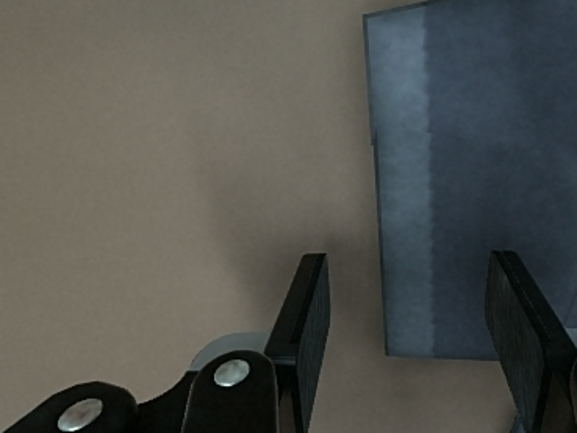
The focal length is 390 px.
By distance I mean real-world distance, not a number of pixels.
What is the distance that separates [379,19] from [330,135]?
0.031m

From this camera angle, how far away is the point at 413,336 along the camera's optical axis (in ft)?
0.376

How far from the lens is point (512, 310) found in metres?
0.073

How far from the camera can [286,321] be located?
77 millimetres

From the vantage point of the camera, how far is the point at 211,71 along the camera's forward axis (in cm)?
10.3

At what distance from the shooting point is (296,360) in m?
0.069

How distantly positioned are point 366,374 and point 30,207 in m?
0.112

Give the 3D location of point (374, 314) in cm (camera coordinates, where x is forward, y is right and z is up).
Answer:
(12.1, 3.0, -3.1)

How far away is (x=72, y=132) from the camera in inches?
4.72

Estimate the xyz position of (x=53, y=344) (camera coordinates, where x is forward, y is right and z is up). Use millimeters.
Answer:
(154, -70, -41)

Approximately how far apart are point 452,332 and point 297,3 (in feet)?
0.328

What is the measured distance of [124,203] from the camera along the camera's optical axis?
0.411 ft

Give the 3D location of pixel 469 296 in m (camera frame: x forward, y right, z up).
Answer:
(0.105, 0.055, -0.024)

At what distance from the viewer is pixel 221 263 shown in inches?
4.96

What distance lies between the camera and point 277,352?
7.0 cm

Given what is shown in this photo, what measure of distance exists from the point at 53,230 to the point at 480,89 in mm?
125
